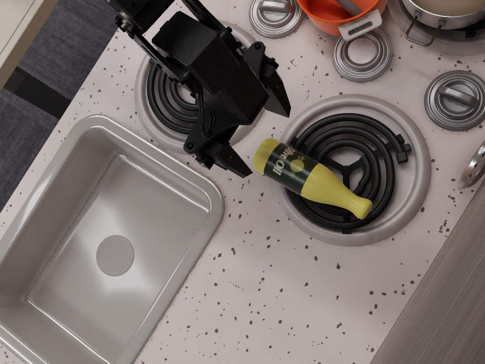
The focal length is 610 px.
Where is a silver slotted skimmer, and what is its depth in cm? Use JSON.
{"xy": [472, 166], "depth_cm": 50.2}
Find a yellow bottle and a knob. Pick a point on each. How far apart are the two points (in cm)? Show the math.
Yellow bottle: pixel (300, 180), depth: about 51.5 cm
Knob: pixel (467, 106), depth: about 52.9 cm
Difference in the image plane: about 16.0 cm
Depth difference = 52.9 - 51.5 = 1.4 cm
Straight-line distance = sqrt(difference in the image plane^2 + depth difference^2) = sqrt(16.0^2 + 1.4^2) = 16.1 cm
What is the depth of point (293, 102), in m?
0.578
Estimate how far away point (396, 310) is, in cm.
52.0
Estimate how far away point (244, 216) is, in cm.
56.9
